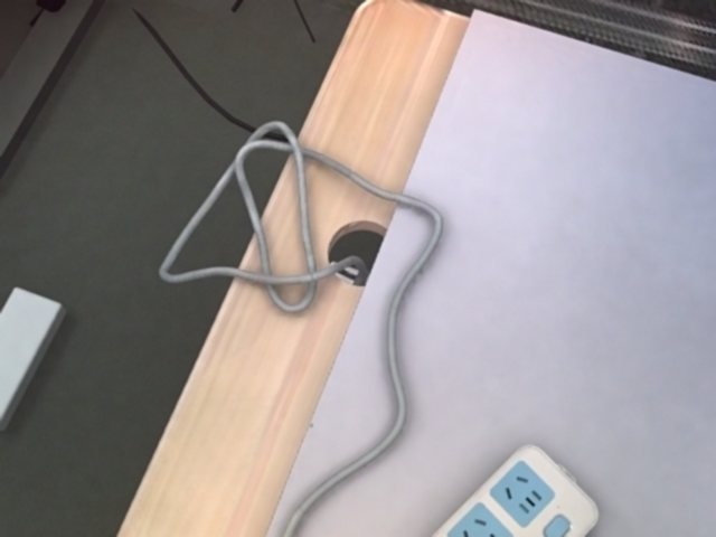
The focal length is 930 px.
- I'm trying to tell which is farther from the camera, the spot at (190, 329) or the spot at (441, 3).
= spot at (441, 3)
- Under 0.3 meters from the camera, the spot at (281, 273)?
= No
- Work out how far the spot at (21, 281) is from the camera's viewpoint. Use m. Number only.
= 1.4
